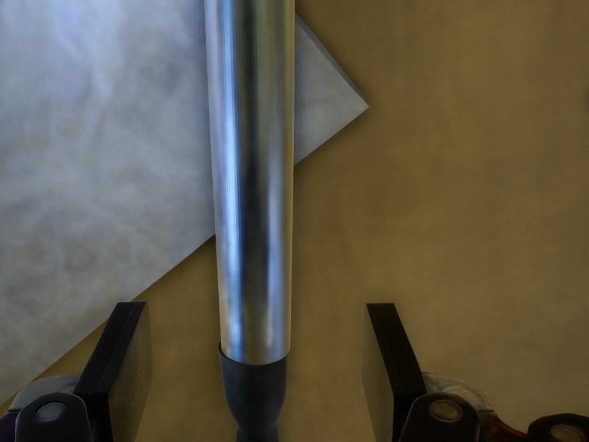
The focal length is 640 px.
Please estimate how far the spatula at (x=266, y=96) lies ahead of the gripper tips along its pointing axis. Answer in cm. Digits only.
0.7
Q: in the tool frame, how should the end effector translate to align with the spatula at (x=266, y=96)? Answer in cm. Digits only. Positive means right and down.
[0.2, -5.7]
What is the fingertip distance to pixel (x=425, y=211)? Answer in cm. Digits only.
6.0
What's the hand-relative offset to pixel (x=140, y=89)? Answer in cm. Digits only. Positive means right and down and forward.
[-3.1, -5.5, 2.8]
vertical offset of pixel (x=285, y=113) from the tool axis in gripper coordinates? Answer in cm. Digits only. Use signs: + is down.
-5.2
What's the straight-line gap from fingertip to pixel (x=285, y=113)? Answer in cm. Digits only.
5.4
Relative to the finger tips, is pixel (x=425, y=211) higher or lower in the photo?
higher
